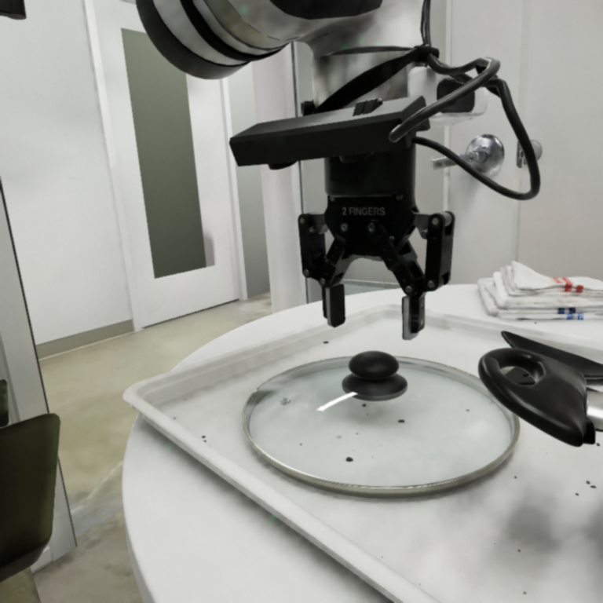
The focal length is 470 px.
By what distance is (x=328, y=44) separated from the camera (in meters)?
0.333

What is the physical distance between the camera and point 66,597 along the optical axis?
3.690 feet

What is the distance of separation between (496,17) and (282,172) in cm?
78.4

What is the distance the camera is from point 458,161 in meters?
0.339

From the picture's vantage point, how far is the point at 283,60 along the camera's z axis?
1.479 meters

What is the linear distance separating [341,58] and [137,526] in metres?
0.355

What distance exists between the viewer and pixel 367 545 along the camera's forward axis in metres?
0.287

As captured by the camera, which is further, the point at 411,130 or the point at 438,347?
the point at 438,347

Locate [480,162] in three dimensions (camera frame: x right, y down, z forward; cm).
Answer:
(40.6, -31.5, 106.4)

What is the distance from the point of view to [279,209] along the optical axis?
5.398ft

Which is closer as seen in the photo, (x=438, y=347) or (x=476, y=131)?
(x=438, y=347)

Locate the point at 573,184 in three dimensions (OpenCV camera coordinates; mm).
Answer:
(717, -307, 1234)

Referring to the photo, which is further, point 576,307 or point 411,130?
point 576,307

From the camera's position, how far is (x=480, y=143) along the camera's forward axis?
41.91 inches

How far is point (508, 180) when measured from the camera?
3.442 feet

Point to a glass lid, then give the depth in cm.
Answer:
[301, 416], 39.5 cm

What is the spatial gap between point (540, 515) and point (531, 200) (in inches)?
46.94

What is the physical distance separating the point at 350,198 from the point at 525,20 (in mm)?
880

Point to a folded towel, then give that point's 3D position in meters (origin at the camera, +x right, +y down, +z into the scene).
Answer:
(557,294), at (0.378, -0.011, 0.692)
